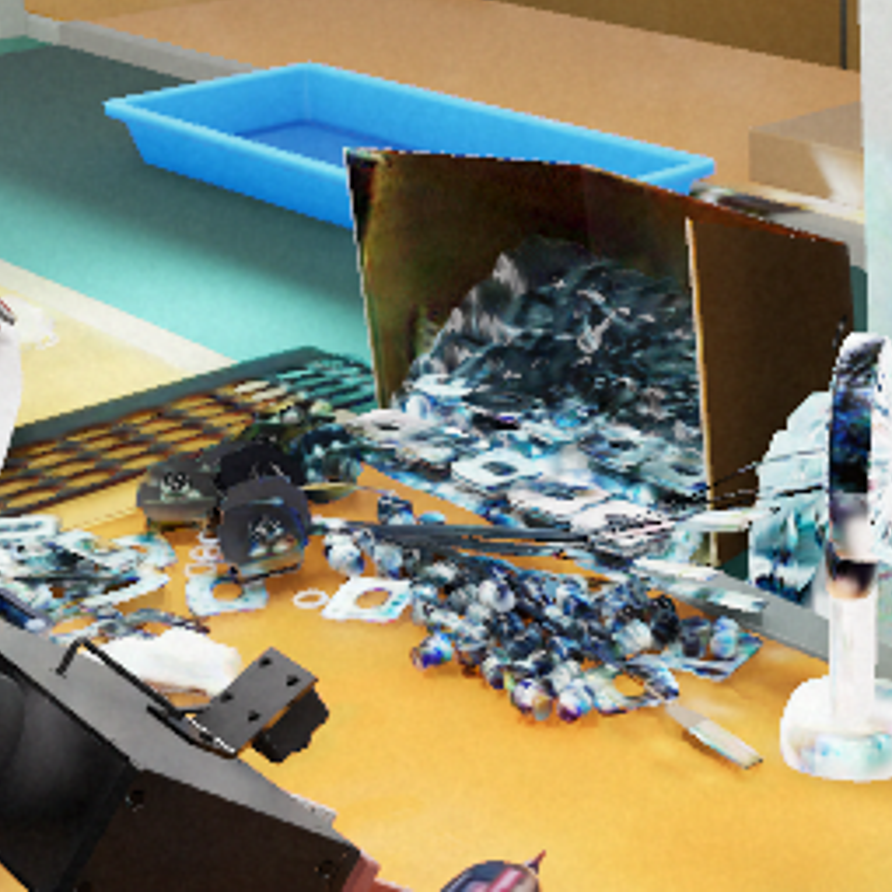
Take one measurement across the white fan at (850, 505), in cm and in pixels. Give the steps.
Physical span ≈ 20.7 cm
Endpoints: (850, 336), (850, 779)
Span in the image = 779 - 336 = 443 px
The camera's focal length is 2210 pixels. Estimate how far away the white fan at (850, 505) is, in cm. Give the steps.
Distance from the camera = focal length * physical span / span in the image = 2210 * 20.7 / 443 = 103.3 cm
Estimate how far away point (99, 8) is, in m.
2.870
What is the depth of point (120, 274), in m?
1.844
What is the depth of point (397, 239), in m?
1.438
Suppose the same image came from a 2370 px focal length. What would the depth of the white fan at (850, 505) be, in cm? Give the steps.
Distance from the camera = focal length * physical span / span in the image = 2370 * 20.7 / 443 = 110.7 cm
